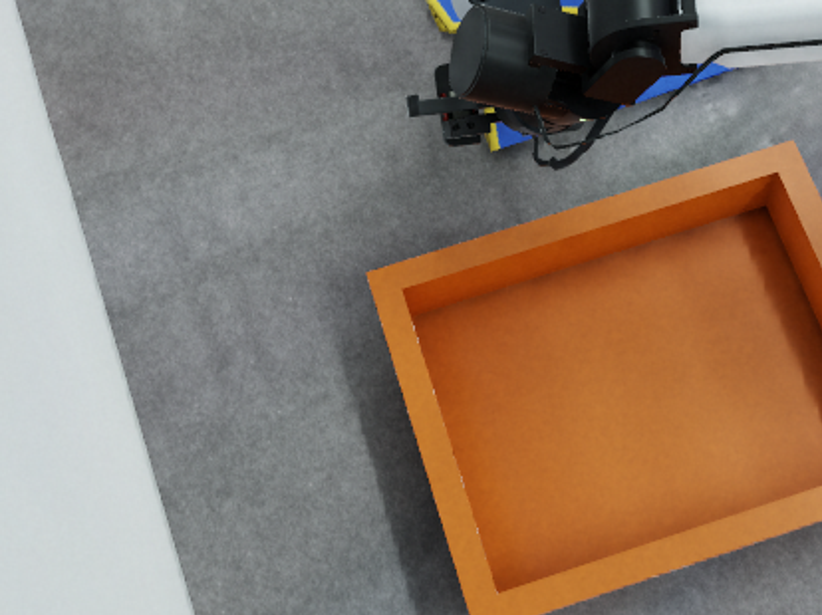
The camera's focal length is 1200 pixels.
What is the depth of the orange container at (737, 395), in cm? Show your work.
Actual span ≈ 27.9 cm
Opposite edges: (595, 202), (713, 557)
Apparent span = sqrt((713 - 595)^2 + (557 - 202)^2) = 374 px
Distance = focal length * actual span / apparent span = 1200 * 27.9 / 374 = 89.5 cm
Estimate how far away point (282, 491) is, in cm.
91.7
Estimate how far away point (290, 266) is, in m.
0.984
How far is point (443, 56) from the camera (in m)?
1.049
